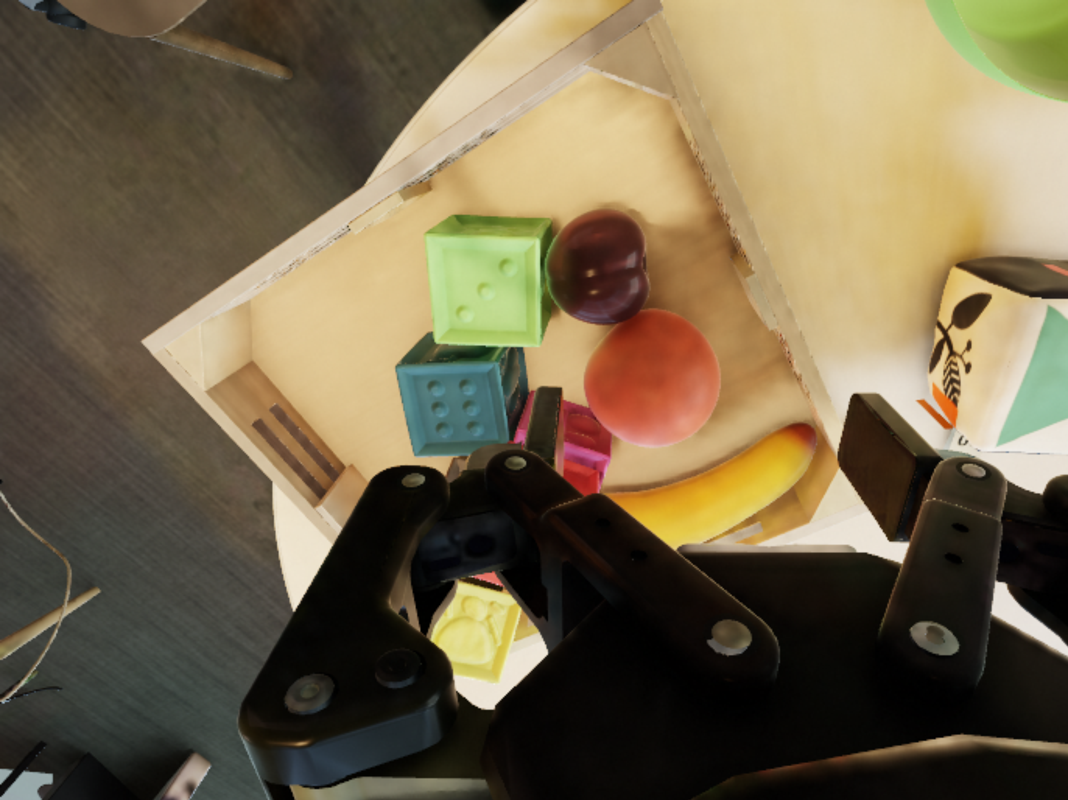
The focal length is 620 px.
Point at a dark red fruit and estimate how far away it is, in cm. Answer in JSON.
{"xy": [595, 260], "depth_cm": 29.6}
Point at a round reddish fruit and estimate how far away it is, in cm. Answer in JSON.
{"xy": [663, 399], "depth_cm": 30.4}
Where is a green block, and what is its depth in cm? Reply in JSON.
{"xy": [514, 304], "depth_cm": 30.5}
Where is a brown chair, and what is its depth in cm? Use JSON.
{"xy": [147, 24], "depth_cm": 83.8}
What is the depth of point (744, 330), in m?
0.358
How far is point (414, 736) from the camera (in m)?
0.074
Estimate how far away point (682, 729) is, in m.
0.072
